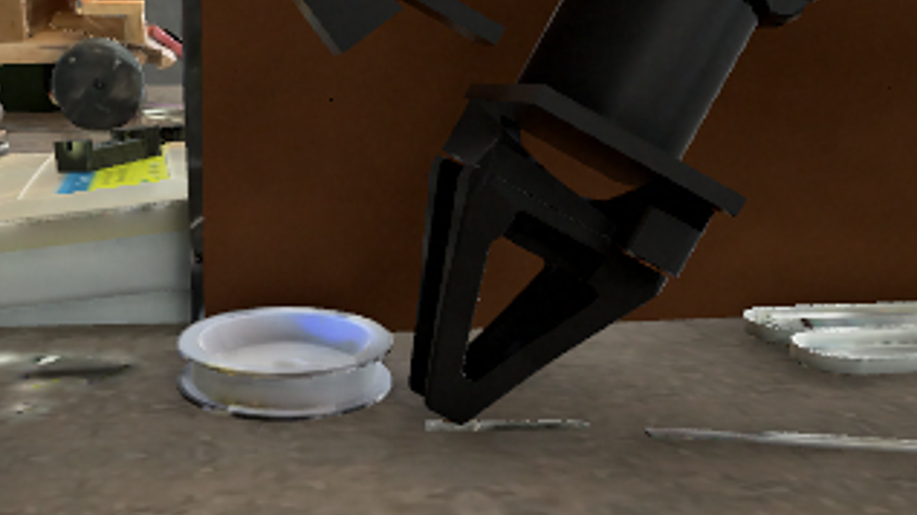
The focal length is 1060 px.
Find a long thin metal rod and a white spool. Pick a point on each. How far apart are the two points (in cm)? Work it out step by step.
Long thin metal rod: at (915, 444), depth ≈ 32.2 cm
White spool: at (279, 342), depth ≈ 40.7 cm
Gap in the image plane ≈ 19.8 cm
Depth gap = 40.7 - 32.2 = 8.5 cm
Distance = √(gap in the image plane² + depth gap²) = √(19.8² + 8.5²) = 21.5 cm
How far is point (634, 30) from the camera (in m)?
0.310
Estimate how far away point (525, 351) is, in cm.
32.7
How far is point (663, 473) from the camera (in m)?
0.309
